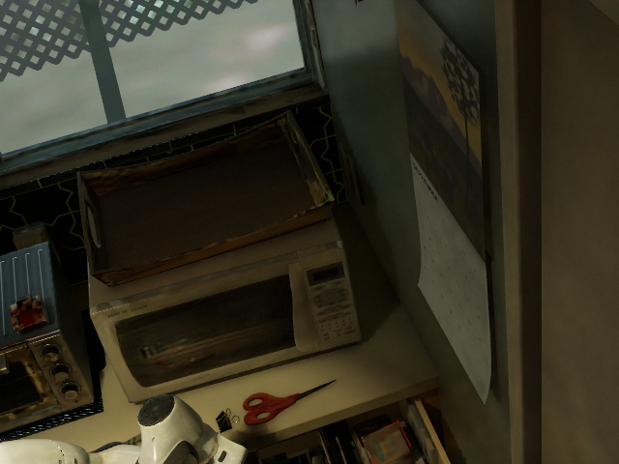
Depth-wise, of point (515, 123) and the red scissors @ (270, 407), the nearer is point (515, 123).
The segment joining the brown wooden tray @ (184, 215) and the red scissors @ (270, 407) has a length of 0.45 meters.
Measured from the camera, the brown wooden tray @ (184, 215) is 1.93 meters away.
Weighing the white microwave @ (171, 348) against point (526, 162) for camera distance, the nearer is point (526, 162).
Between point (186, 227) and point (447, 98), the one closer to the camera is point (447, 98).
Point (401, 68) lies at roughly 1.37 meters from the camera.
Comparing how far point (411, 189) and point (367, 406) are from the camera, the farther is point (367, 406).
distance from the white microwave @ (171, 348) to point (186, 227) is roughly 0.25 meters
